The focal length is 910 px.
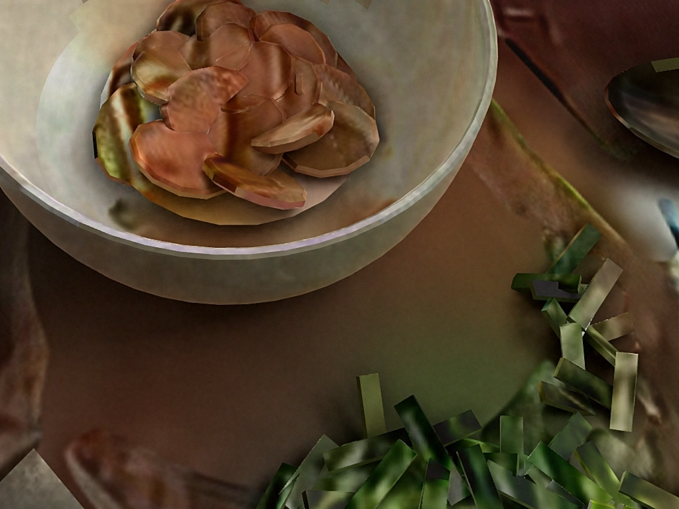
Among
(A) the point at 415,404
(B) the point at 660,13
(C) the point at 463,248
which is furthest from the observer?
(B) the point at 660,13

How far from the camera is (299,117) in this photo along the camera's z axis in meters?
0.259

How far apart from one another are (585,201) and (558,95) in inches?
1.70

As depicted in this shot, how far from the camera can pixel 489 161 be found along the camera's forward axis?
0.992 ft

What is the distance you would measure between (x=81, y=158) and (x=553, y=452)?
0.160 meters

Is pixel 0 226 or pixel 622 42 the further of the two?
pixel 622 42

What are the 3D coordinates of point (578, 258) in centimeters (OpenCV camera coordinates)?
(7.4, 0.1, 28.3)

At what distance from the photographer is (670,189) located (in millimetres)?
305

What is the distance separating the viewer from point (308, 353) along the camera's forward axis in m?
0.264

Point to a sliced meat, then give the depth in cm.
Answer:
[256, 123], 26.0 cm

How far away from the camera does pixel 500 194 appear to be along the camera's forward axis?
11.68 inches

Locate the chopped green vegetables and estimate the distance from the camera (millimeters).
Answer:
(357, 466), 241 millimeters

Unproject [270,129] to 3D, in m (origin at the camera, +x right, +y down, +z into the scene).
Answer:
(-0.020, -0.036, 0.260)

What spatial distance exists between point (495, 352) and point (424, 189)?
75 millimetres

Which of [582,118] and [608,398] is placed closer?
[608,398]

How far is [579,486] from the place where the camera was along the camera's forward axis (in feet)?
0.773

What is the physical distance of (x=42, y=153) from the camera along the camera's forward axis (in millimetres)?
265

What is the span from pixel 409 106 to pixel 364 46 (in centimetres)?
2.9

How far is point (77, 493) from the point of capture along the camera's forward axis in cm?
23.9
